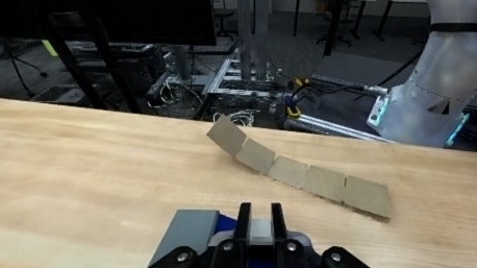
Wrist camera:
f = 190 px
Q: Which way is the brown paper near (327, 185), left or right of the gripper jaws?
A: My answer: right.
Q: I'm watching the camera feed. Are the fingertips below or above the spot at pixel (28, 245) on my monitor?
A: In the 2D image, the fingertips are above the spot at pixel (28, 245).
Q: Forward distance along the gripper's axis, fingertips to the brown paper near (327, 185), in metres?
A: About 0.118 m.
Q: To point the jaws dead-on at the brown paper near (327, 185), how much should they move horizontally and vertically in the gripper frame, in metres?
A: Move 0.086 m to the right and 0.032 m down.
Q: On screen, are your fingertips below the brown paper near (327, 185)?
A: Yes.
